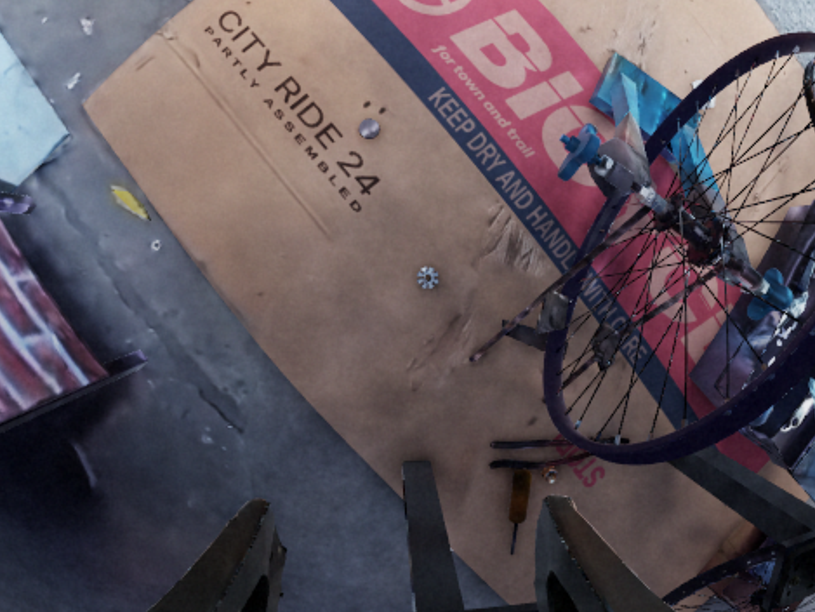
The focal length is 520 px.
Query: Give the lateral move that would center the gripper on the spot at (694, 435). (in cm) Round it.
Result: Close to 23 centimeters to the right.
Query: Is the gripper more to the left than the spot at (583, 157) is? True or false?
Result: true
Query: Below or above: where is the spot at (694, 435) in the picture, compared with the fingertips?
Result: In the picture, the spot at (694, 435) is above the fingertips.
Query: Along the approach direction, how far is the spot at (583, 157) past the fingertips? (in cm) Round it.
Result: 40 centimeters more.
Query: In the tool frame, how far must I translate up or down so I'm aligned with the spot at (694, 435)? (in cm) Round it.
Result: Move 18 centimeters down.
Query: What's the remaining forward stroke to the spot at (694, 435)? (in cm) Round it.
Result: Looks like 19 centimeters.
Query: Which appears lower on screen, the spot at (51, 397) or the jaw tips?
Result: The jaw tips are lower in the shot.
